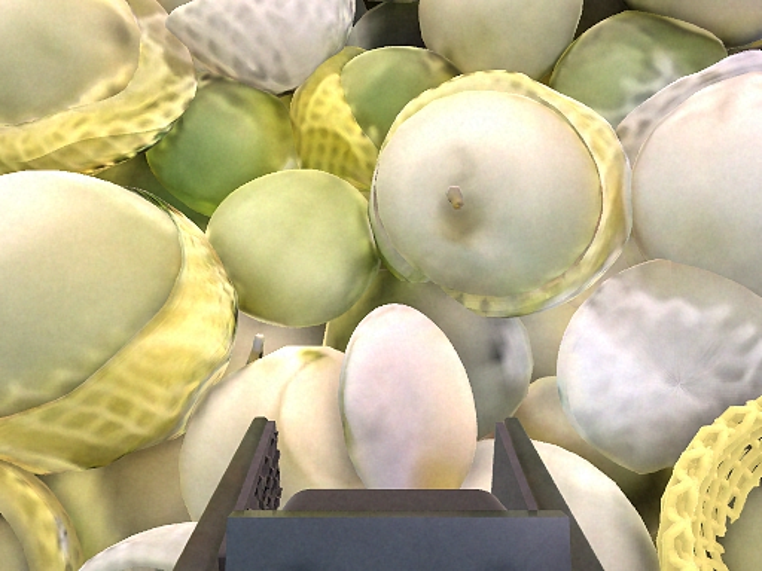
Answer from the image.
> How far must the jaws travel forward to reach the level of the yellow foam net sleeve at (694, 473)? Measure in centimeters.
About 1.4 centimeters
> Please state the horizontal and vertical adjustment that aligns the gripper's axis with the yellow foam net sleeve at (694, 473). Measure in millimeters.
Right by 95 millimeters, down by 14 millimeters
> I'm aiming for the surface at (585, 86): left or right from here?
Right
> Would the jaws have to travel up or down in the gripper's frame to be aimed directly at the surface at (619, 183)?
Up
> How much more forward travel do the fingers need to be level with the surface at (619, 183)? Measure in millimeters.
About 84 millimeters
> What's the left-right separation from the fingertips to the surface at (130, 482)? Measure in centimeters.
Left by 8.8 centimeters
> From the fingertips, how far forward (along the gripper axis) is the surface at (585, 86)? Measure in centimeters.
About 14.0 centimeters
